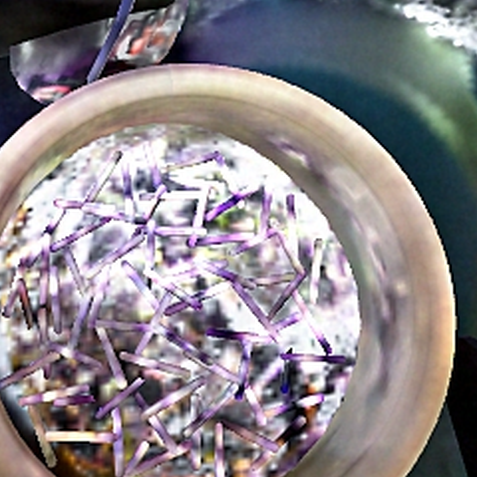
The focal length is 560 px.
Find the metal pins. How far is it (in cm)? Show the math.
Position in the image: (297, 364)
Edge pixels: (33, 188), (301, 456)
Apparent size = sqrt((301 - 33)**2 + (456 - 188)**2) = 379 px
Actual size ~ 7.3 cm
Distance from the camera = focal length * actual size / apparent size = 560 * 7.3 / 379 = 10.8 cm
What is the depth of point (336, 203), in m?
0.124
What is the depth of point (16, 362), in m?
0.103
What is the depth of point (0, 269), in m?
0.109
